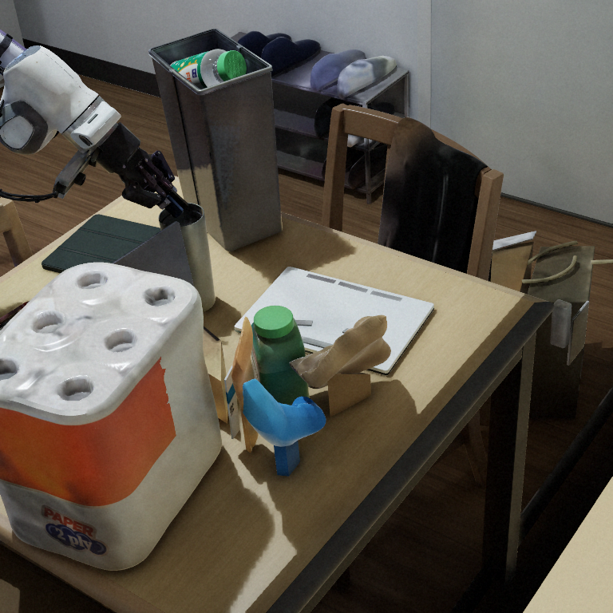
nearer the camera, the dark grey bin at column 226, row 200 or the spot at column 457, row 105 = the dark grey bin at column 226, row 200
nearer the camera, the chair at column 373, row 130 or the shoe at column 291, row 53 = the chair
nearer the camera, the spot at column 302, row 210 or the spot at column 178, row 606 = the spot at column 178, row 606
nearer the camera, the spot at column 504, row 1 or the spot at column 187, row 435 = the spot at column 187, row 435
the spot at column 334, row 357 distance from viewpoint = 1.56 metres
